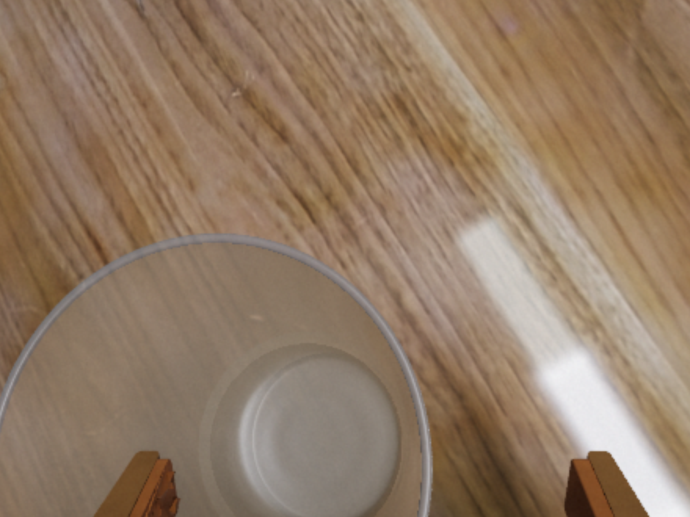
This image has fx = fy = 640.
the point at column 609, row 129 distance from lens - 0.229 metres
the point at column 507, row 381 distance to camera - 0.217 metres
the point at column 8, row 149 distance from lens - 0.285 metres
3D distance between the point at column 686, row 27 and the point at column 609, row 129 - 0.048 metres
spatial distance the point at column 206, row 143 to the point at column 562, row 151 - 0.140 metres
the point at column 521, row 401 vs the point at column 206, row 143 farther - The point at column 206, row 143
